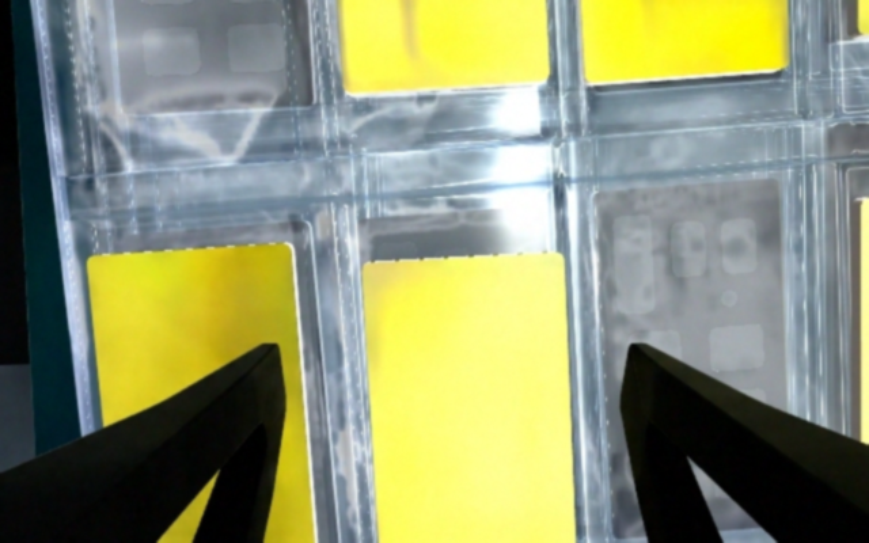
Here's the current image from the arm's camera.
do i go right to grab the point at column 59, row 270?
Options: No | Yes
No
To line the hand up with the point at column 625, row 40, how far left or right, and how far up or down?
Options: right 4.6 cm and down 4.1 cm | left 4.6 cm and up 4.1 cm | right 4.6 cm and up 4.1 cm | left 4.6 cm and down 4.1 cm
right 4.6 cm and up 4.1 cm
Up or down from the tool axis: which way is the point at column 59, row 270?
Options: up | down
down
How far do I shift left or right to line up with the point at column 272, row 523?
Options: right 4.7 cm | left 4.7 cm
left 4.7 cm
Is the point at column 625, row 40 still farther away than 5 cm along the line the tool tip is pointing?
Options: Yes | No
Yes
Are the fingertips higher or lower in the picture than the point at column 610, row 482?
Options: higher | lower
higher
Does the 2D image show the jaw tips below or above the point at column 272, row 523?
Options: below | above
above
